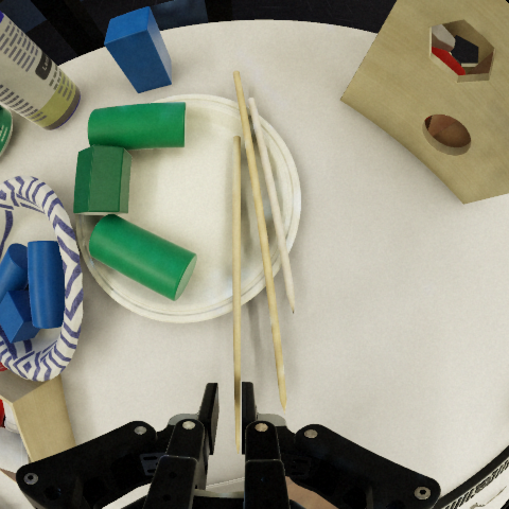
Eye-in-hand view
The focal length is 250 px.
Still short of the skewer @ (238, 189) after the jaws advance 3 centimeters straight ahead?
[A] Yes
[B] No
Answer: [B] No
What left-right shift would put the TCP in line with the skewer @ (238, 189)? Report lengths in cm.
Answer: right 0.4 centimeters
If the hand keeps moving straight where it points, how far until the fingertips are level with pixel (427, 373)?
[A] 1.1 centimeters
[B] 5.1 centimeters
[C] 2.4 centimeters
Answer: [C] 2.4 centimeters
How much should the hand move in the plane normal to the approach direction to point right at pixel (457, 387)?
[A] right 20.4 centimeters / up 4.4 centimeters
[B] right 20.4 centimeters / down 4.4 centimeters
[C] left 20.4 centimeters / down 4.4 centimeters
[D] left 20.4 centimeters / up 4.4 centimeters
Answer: [B] right 20.4 centimeters / down 4.4 centimeters
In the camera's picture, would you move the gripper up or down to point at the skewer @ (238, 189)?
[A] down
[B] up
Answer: [B] up
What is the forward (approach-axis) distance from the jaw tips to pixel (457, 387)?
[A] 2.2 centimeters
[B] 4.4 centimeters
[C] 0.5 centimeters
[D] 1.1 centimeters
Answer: [A] 2.2 centimeters
